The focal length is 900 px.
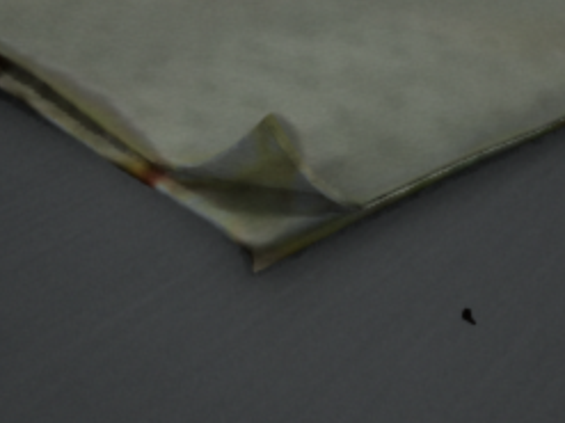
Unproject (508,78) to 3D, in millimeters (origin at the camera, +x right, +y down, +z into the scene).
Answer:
(61, -36, 239)

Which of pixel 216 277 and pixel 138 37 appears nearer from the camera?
pixel 216 277

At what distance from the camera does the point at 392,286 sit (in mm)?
173

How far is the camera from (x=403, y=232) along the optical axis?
18.9cm

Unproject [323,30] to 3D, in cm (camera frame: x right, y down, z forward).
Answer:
(1.2, -5.4, 26.7)

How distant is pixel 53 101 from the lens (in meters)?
0.233

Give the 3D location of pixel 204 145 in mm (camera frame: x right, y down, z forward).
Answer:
(-18, -16, 212)

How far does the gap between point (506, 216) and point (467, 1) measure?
0.390ft

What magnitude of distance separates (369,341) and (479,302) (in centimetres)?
2.4

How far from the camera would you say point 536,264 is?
178 millimetres

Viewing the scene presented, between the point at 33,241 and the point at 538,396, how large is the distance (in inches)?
4.07

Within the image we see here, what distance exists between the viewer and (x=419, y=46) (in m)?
0.256

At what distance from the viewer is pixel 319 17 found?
0.275 meters

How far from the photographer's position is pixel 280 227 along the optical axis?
18.4 cm

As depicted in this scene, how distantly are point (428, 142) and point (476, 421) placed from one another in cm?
8.1

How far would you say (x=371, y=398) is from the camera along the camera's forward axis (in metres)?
0.149

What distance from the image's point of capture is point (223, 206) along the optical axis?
19.4 cm

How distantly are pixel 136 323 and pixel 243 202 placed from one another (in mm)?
40

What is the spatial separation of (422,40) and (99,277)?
0.127m
